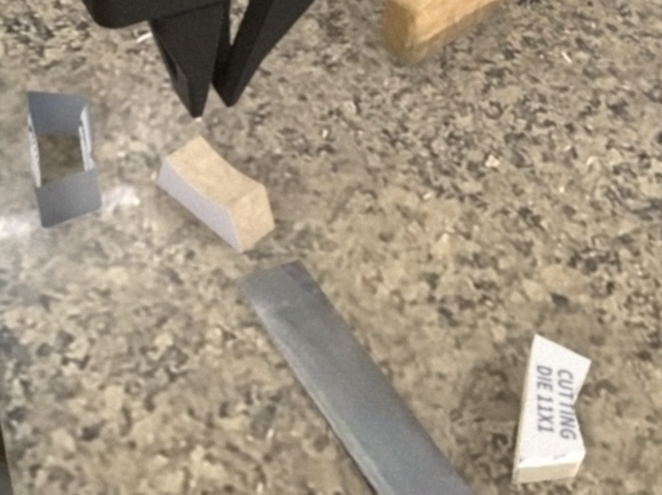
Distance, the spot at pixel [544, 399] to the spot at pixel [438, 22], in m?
around 0.188 metres

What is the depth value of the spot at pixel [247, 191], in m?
around 0.453 metres

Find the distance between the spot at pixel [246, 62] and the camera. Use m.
around 0.383 metres

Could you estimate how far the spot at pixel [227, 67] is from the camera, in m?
around 0.399 metres

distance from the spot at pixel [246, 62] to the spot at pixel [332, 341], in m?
around 0.111 metres

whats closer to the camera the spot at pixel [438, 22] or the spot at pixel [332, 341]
the spot at pixel [332, 341]

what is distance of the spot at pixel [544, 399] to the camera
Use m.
around 0.405 metres

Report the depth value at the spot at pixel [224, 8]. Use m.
around 0.401 metres

